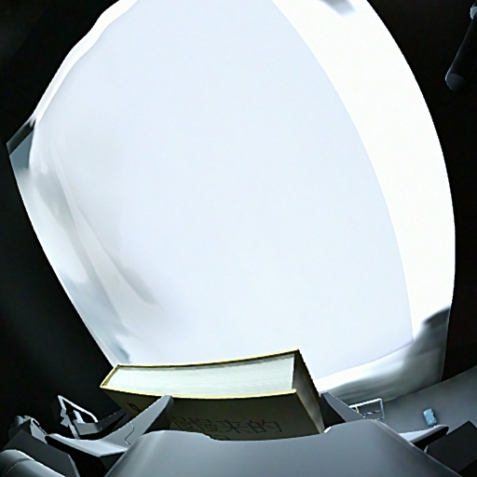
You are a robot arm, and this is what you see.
In the wrist camera image, what side-to-side and up-down translation aligns the tool tip with pixel (206,365) (centimeters)?
2.6 cm to the left / 1.3 cm up.
In the wrist camera image, what side-to-side and up-down translation aligns the tool tip with pixel (434,415) (centimeters)?
32.9 cm to the right / 21.2 cm down.
Determine whether pixel (314,397) is within 3.6 cm of the end-effector fingertips. Reply YES or NO.
NO.
How much more forward travel do the fingers need to be level with pixel (206,365) (centimeters)?
2.4 cm.
Approach-axis distance from fingertips to pixel (434,415), please. (in centimeters)
8.6 cm.
